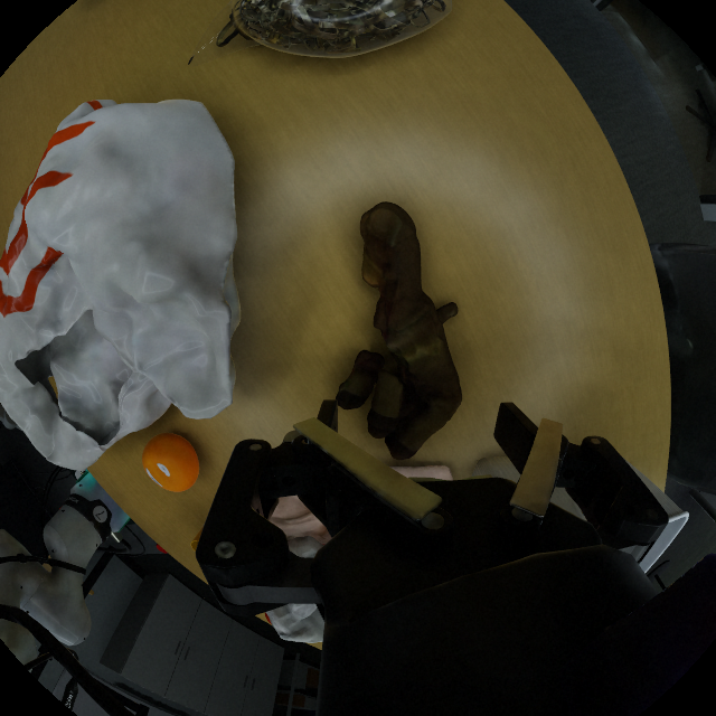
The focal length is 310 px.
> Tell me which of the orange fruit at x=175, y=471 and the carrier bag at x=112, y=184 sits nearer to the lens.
the carrier bag
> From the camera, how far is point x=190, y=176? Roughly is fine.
18 cm
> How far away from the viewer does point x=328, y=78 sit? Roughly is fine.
21 cm
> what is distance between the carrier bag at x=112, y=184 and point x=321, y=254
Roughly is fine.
19 cm
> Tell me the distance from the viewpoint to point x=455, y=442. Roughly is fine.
33 cm
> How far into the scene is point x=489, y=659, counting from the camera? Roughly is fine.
2 cm
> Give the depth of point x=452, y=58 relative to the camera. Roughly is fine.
20 cm
